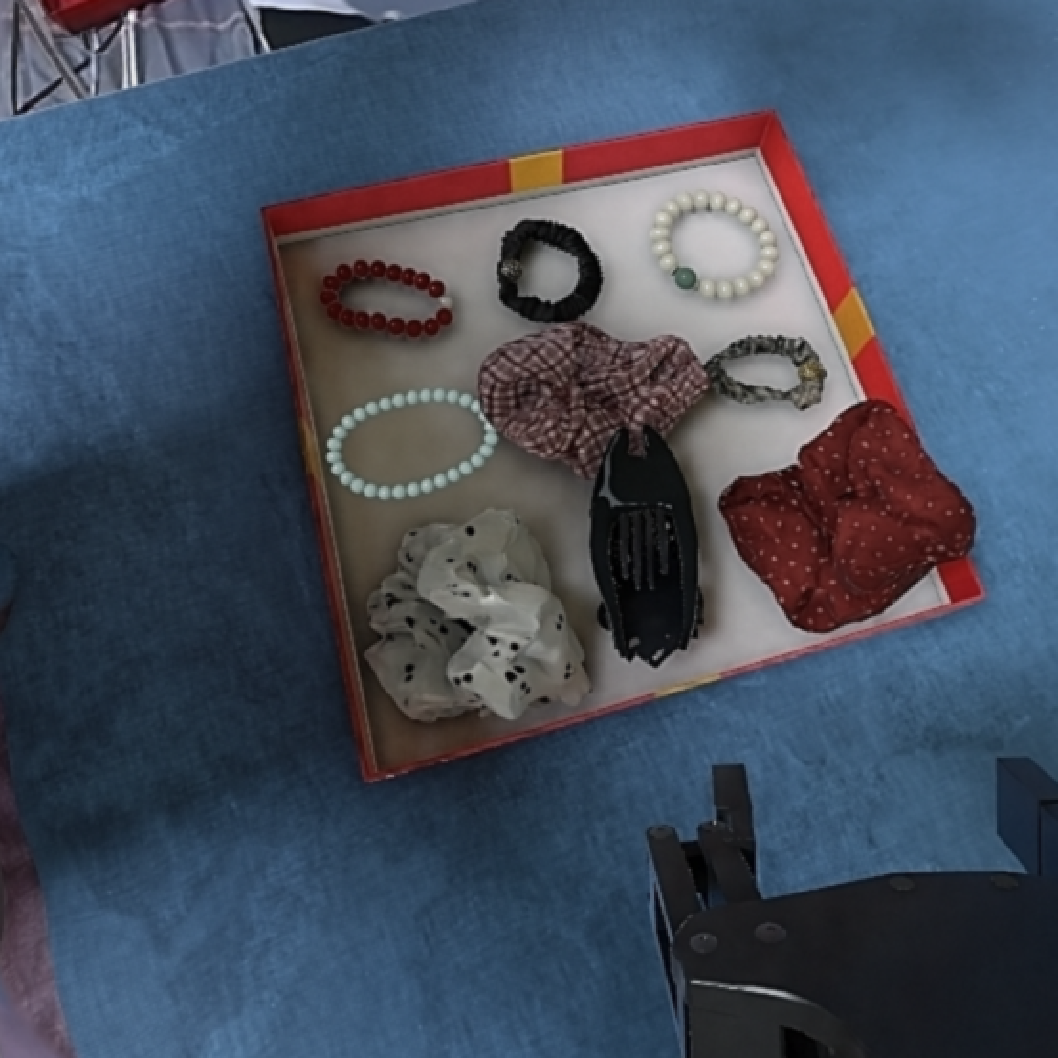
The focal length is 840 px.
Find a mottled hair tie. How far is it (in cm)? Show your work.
Pixel: (806, 364)
Edge pixels: (706, 361), (824, 377)
Span in pixels = √((824 − 706)² + (377 − 361)²) = 119 px
Actual span ≈ 5.8 cm
Distance from the camera = focal length × actual span ÷ span in pixels = 840 × 5.8 ÷ 119 = 40.9 cm
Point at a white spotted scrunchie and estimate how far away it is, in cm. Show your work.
Pixel: (437, 622)
Edge pixels: (437, 524), (490, 713)
Span in pixels = √((490 − 437)² + (713 − 524)²) = 196 px
Actual span ≈ 8.1 cm
Distance from the camera = focal length × actual span ÷ span in pixels = 840 × 8.1 ÷ 196 = 34.7 cm
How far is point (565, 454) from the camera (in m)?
0.37
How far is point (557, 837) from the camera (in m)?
0.34
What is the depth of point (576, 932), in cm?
32.9
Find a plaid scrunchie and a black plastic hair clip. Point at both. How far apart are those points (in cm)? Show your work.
Plaid scrunchie: pixel (571, 368), depth ≈ 38.0 cm
Black plastic hair clip: pixel (649, 613), depth ≈ 35.2 cm
Difference in the image plane ≈ 11.1 cm
Depth difference = 38.0 − 35.2 = 2.8 cm
Distance = √(difference in the image plane² + depth difference²) = √(11.1² + 2.8²) = 11.4 cm
